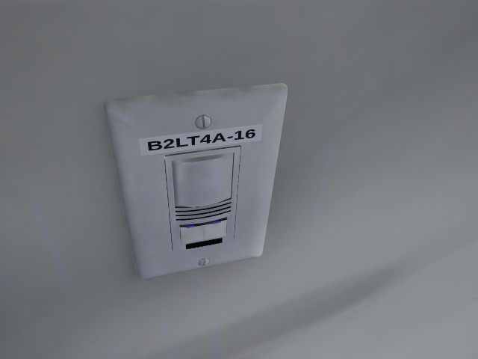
Width-wise, the white wall switch located at (220, 141) comes in at 7.4 centimetres.
